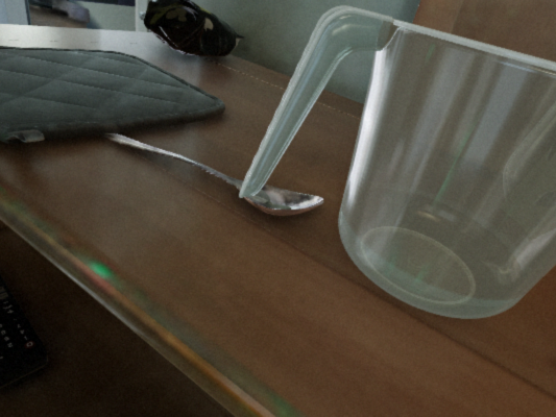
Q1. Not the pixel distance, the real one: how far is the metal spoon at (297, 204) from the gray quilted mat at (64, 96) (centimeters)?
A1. I'd say 21.2 cm.

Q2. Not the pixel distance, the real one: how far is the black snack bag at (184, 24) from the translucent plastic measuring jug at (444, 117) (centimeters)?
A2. I'd say 63.0 cm.

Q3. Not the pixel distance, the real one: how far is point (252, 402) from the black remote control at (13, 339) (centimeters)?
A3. I'd say 31.9 cm.

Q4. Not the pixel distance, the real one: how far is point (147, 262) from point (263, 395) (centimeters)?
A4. I'd say 8.3 cm.

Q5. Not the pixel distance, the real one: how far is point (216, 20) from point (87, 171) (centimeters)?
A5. I'd say 43.5 cm.

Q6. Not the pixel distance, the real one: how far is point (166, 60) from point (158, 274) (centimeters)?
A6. I'd say 43.6 cm.

